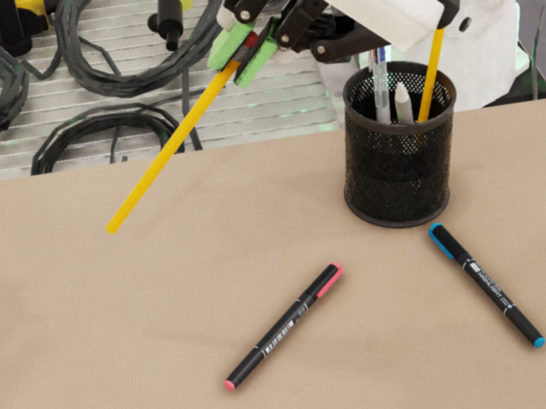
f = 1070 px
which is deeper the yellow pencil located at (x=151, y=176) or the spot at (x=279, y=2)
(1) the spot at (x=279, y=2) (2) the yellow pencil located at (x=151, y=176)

1

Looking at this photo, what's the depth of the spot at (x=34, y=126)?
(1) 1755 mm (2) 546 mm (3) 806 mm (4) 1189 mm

4

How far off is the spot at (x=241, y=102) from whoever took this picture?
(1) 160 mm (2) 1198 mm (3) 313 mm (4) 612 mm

2

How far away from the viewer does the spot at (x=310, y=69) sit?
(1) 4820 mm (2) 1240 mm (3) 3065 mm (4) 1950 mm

2

